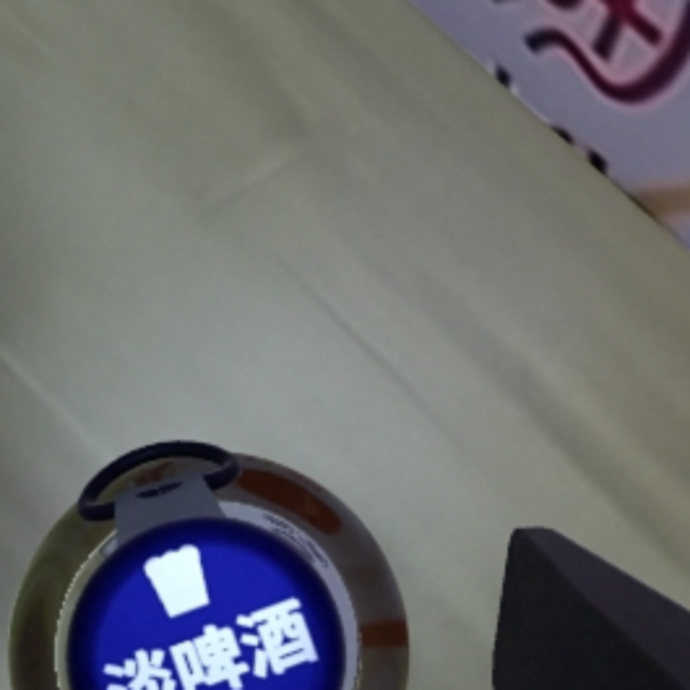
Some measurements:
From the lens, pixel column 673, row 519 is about 363mm away.
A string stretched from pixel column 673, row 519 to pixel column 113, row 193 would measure 174mm.
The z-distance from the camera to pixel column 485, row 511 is 359mm.
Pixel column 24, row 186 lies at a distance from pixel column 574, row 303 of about 153mm.
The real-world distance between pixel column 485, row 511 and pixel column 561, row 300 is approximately 62mm.
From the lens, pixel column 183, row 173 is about 371mm away.
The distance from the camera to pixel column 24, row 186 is 366mm.
